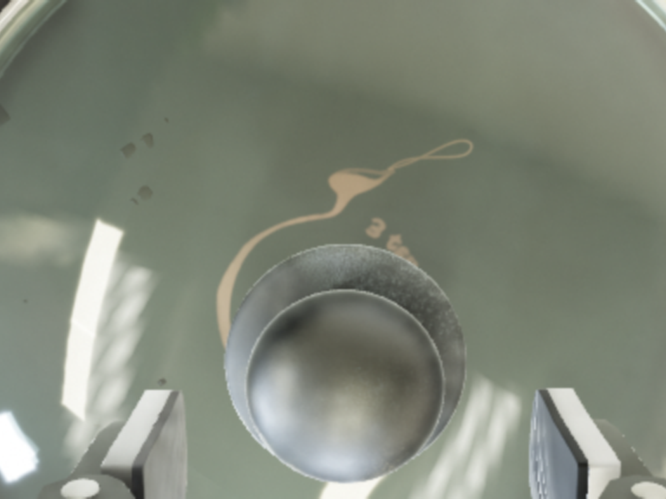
Measured from the camera, the spot at [245, 411] is 9.4 inches away.
Depth-wise, of the spot at [51, 491] and the spot at [287, 388], the nearer is the spot at [51, 491].
The depth at the spot at [587, 468] is 5.6 inches.
